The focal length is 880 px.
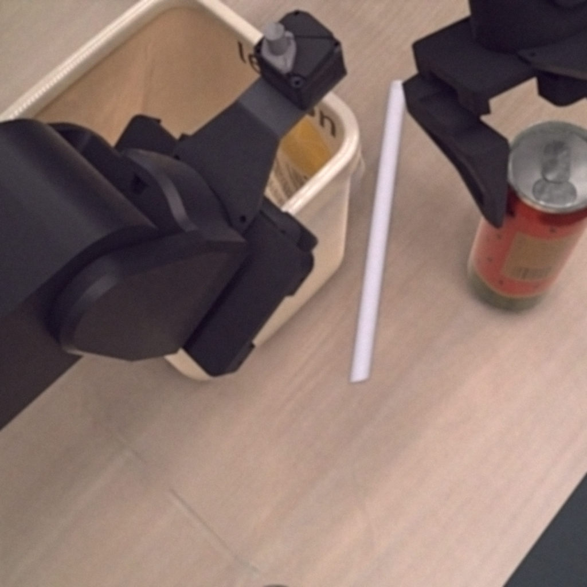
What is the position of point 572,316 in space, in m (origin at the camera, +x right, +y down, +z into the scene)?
(0.181, 0.015, 0.574)

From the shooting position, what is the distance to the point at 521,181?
0.452 meters

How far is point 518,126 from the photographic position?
0.628 meters

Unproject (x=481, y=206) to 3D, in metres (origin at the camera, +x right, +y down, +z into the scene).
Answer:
(0.099, -0.046, 0.468)

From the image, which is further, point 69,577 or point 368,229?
point 368,229

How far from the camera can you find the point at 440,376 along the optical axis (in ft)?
1.851

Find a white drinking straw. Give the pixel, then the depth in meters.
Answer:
(362, 336), 0.565 meters

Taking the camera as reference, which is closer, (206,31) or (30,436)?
(206,31)

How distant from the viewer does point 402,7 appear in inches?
26.47

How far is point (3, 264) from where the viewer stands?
0.261 metres

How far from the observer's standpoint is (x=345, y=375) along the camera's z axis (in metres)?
0.568

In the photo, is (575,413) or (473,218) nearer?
(575,413)

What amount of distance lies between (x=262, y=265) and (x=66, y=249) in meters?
0.105

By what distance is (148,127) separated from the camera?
372 mm

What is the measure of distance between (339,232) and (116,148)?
0.195 m

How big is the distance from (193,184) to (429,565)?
304 millimetres

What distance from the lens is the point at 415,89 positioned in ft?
1.424

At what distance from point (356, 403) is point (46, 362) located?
298mm
